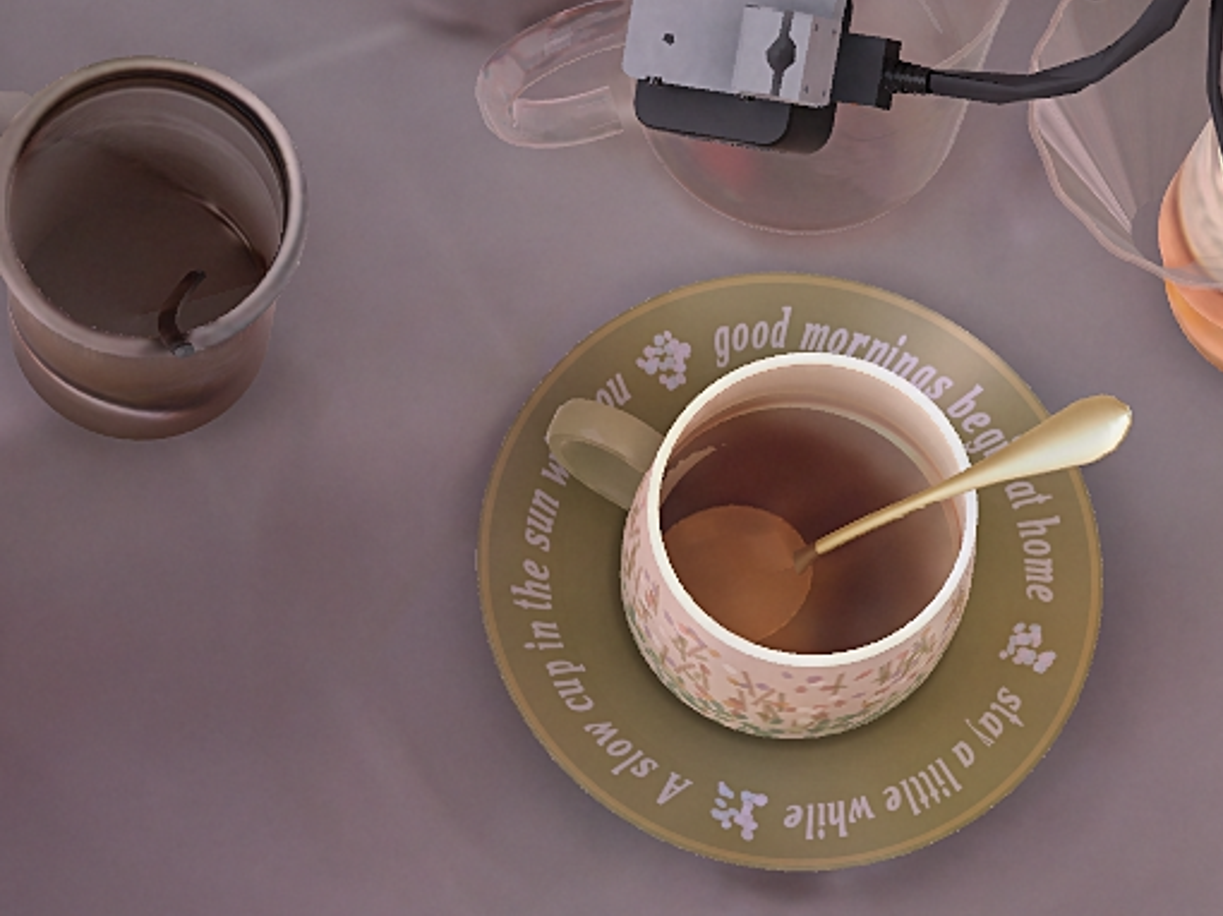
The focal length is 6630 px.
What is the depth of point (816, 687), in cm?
173.0
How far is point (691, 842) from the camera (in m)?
1.745
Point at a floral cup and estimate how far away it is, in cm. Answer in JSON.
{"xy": [809, 627], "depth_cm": 175.2}
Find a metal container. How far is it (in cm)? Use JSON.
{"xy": [171, 255], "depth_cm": 180.4}
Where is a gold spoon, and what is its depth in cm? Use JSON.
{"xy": [1101, 416], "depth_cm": 171.6}
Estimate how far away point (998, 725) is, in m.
1.773
